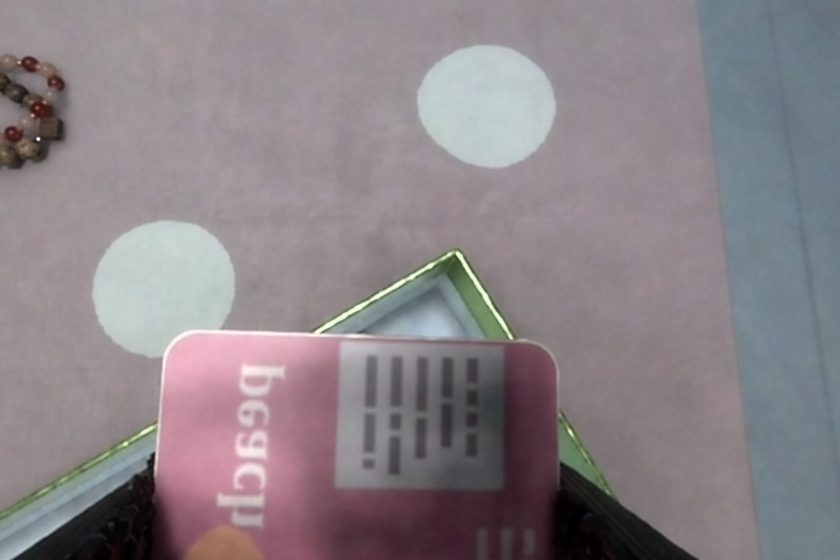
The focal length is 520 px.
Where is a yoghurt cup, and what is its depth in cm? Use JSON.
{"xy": [281, 516], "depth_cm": 7.8}
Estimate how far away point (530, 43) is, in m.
0.284
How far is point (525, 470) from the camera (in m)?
0.081
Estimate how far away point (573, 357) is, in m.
0.256
